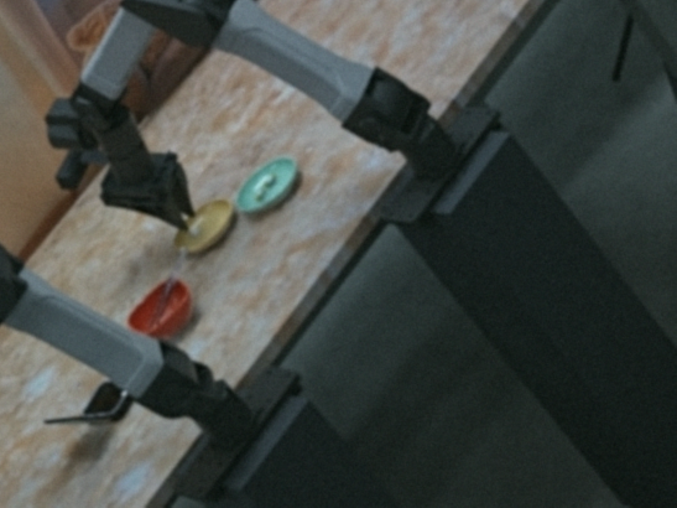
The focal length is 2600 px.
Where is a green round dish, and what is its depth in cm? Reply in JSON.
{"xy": [279, 190], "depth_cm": 355.4}
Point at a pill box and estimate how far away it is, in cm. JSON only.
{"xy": [110, 410], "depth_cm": 338.3}
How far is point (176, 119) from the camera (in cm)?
393.8
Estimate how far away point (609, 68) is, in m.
4.792
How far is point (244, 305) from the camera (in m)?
3.380
